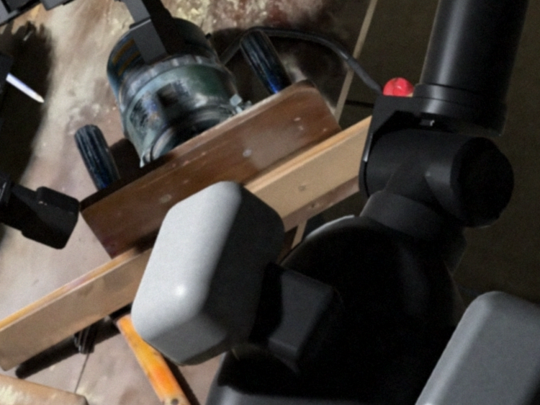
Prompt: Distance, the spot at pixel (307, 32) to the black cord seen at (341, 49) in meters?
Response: 0.05 meters.

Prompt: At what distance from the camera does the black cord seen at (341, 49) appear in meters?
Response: 3.99 meters.

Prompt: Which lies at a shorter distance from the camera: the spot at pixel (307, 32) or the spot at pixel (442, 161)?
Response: The spot at pixel (442, 161).

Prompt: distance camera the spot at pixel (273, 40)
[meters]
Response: 4.03 meters.

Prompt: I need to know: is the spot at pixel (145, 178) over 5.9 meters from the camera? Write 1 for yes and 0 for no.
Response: 0

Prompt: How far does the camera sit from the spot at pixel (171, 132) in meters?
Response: 3.84 meters.

